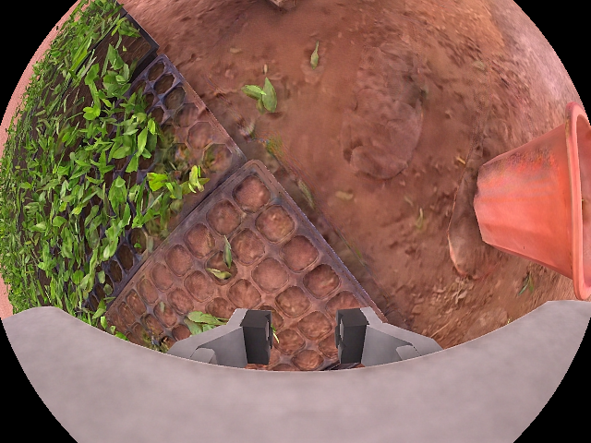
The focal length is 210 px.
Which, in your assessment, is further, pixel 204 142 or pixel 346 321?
pixel 204 142

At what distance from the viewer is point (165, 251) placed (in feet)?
0.786

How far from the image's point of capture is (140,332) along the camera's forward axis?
256mm

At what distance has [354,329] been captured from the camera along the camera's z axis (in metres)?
0.066

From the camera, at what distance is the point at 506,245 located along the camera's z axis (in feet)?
0.612

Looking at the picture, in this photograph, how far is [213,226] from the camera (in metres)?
0.240

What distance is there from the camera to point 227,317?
9.70 inches

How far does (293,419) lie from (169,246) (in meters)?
0.269

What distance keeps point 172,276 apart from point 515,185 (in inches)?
17.61

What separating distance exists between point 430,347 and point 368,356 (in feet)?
0.084

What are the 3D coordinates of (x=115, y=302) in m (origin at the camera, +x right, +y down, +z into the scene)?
(-0.302, 0.136, 0.252)

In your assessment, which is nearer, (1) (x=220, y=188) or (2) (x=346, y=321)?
(2) (x=346, y=321)

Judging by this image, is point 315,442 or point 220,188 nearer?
point 315,442

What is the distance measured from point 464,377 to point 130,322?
1.358ft

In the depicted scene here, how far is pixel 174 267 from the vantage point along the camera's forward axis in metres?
0.244

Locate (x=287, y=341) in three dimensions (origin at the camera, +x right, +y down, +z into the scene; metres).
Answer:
(-0.010, 0.155, 0.245)

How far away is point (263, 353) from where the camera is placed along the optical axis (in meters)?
0.068
